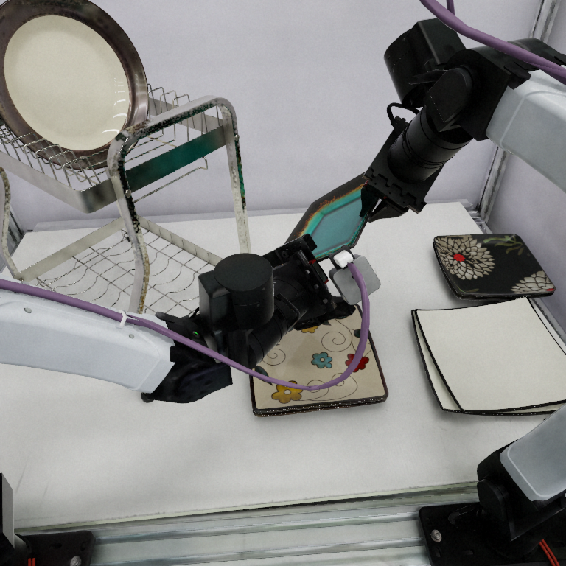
the black square plate seen at <505, 275> z-depth (metres): 0.895
the point at <333, 123> farther than the silver metal dish rack seen at <165, 114> by (metres): 0.470
Distance (the black square plate seen at <505, 275>, the white square plate seen at <471, 358>) (metres): 0.250
camera proximity the point at <256, 563> vs the point at <75, 440>: point at <256, 563>
the point at <308, 379> range from camera (metres): 0.717
